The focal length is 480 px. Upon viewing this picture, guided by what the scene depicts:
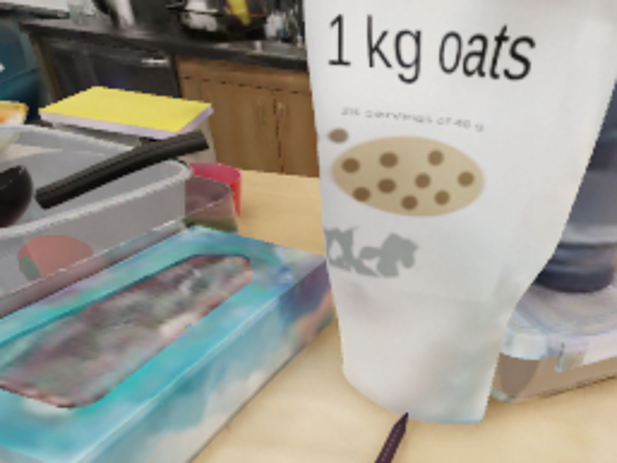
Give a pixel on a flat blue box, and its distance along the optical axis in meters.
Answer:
[78, 454], 0.229 meters

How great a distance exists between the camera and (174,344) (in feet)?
0.98

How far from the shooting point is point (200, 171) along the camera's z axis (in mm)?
653

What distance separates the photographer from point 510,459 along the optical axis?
0.25 meters

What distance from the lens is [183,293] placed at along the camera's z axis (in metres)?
0.36

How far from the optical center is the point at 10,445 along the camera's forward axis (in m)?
0.24

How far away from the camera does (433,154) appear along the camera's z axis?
0.771 feet

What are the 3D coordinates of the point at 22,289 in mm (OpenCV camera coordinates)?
(-156, 46, 350)

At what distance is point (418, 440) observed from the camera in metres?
0.28

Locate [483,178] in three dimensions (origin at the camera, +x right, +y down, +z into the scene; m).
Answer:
(0.084, -0.023, 0.225)

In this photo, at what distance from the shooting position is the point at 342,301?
0.974ft
